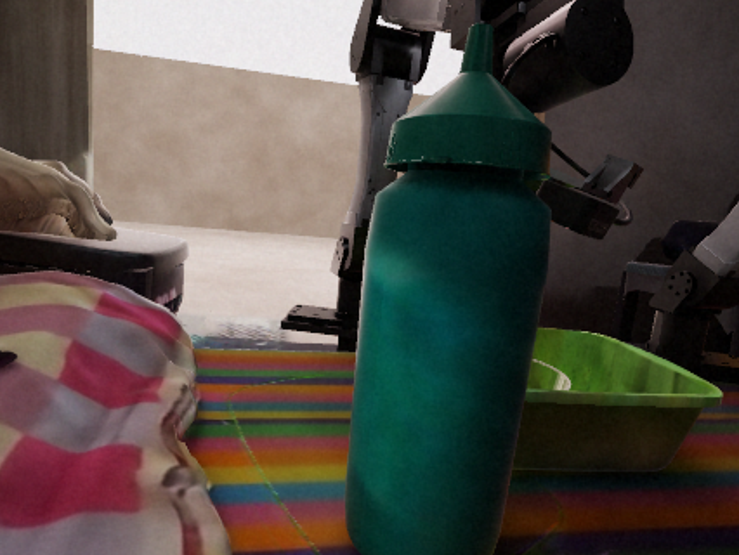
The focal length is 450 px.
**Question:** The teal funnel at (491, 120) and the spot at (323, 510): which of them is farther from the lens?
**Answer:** The spot at (323, 510), it's more distant.

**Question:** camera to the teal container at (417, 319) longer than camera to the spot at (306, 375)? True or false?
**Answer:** false

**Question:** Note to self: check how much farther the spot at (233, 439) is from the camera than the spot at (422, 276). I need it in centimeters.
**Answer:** Just about 14.7 cm.

